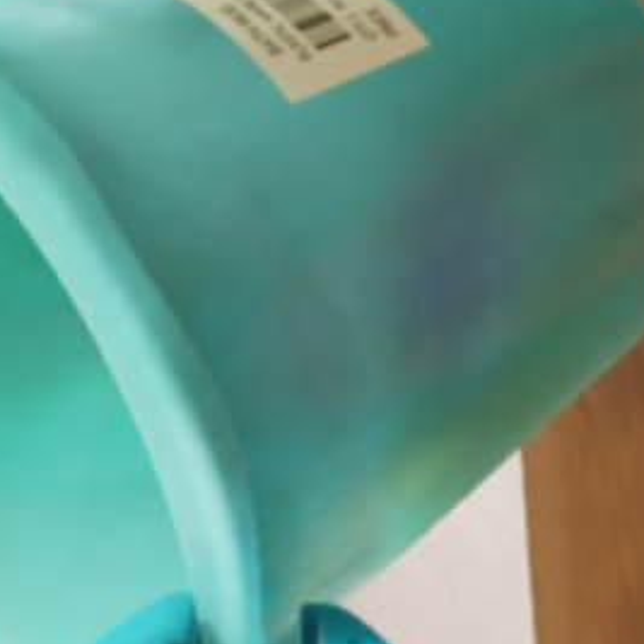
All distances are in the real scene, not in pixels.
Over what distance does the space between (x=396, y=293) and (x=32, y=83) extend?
52mm

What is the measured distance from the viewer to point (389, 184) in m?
0.181

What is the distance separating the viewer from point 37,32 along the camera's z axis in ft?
0.572

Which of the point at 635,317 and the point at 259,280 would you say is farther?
the point at 635,317

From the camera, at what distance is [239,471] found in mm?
149

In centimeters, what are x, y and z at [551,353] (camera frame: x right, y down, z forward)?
(3.4, 0.5, 20.8)

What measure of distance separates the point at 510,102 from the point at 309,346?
52mm

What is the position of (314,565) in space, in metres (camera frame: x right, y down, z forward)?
(-0.001, 0.031, 0.178)

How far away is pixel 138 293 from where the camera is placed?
14.7 cm

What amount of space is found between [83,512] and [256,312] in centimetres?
10.5

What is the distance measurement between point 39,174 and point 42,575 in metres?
0.117

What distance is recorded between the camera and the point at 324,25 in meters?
0.188

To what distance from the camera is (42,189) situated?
14.9cm

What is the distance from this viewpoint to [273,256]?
0.549 ft

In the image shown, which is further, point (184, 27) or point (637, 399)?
point (637, 399)

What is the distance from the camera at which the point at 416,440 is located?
0.186 m

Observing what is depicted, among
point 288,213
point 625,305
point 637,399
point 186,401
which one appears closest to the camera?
point 186,401
